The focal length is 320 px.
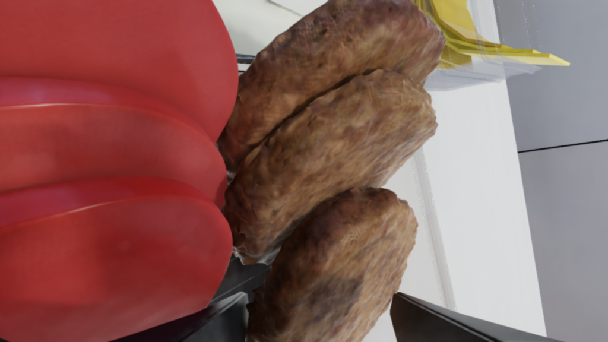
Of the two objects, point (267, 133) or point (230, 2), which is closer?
point (267, 133)

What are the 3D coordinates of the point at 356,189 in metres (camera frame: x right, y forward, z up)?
(0.019, 0.118, -0.007)

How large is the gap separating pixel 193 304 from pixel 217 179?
41 millimetres

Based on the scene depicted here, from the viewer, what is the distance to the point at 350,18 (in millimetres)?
78

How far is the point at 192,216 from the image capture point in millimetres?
71

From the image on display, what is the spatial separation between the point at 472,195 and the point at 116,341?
0.345 meters

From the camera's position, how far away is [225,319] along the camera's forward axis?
87mm

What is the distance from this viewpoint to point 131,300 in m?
0.074

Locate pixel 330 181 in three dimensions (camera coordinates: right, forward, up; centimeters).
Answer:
(0.8, 10.0, -0.3)

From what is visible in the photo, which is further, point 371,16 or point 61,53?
point 371,16

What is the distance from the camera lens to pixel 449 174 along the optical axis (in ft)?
0.978

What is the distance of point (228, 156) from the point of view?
0.088 meters

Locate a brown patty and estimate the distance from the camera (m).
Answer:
[370, 255], 0.118 m

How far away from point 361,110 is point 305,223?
4.1cm

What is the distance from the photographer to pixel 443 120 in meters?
0.301

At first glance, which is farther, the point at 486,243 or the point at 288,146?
the point at 486,243

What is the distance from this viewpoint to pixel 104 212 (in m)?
0.054

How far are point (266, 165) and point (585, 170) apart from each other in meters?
0.763
